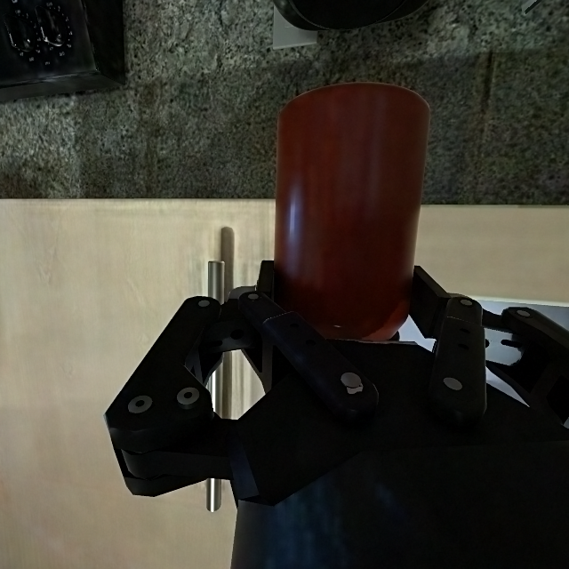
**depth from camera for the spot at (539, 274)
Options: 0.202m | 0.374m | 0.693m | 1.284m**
0.202m

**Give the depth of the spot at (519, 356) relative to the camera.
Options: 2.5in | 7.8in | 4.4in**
4.4in

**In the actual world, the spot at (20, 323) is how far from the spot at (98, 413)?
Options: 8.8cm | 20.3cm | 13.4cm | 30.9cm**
13.4cm

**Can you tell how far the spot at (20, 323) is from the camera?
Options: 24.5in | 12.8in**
12.8in

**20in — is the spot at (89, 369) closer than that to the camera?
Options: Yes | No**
Yes

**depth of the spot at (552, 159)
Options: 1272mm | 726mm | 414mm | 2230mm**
414mm

